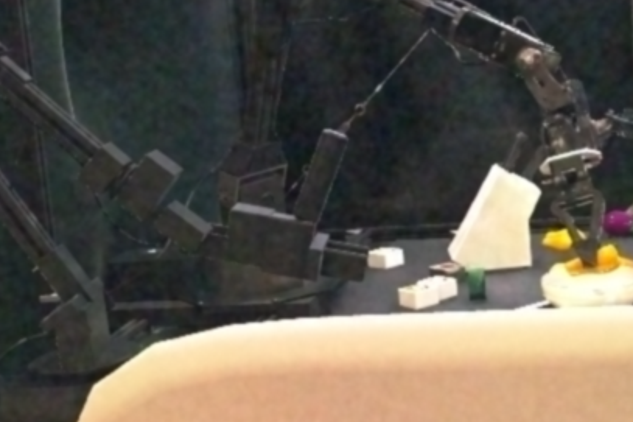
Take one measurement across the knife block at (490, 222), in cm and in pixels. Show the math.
Actual size ≈ 10.0 cm
Edges: (468, 211), (530, 244)
Apparent size = √((530 - 468)² + (244 - 211)²) = 70 px
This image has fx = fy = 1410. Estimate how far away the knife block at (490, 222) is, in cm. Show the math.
Distance from the camera = focal length · actual size / apparent size = 1410 · 10.0 / 70 = 201.4 cm
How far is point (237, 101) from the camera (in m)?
2.151
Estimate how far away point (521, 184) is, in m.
1.863
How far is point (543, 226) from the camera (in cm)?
211.7
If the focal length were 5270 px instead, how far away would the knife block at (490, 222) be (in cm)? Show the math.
Distance from the camera = focal length · actual size / apparent size = 5270 · 10.0 / 70 = 752.9 cm
